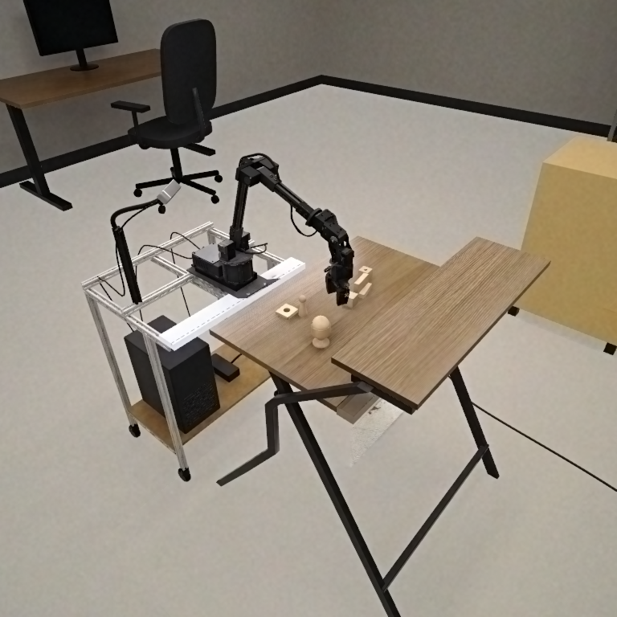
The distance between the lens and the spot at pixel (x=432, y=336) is 3.5 ft.
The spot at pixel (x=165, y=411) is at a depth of 5.2 ft.
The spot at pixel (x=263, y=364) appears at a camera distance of 4.0 ft.
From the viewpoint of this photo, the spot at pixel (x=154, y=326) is 5.7 ft away.
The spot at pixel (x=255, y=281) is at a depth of 5.0 ft.
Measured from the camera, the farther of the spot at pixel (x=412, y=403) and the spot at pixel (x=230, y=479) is the spot at pixel (x=230, y=479).
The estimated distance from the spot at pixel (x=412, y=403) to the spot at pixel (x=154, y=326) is 3.5 ft.
